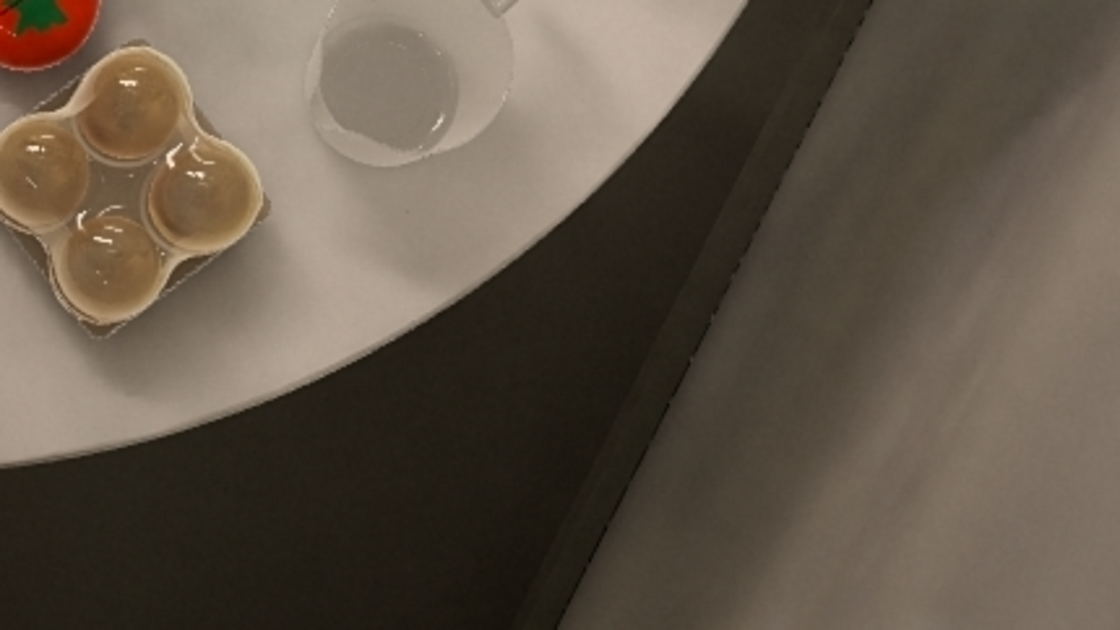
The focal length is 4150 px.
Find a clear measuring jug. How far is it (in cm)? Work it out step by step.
Position in the image: (376, 66)
Endpoints: (328, 12), (513, 77)
Apparent size = √((513 − 328)² + (77 − 12)²) = 196 px
Physical size ≈ 8.7 cm
Depth = focal length × physical size ÷ apparent size = 4150 × 8.7 ÷ 196 = 184.2 cm
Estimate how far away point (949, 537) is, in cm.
173.4
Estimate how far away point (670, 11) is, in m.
1.833
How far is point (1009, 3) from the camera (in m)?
2.170
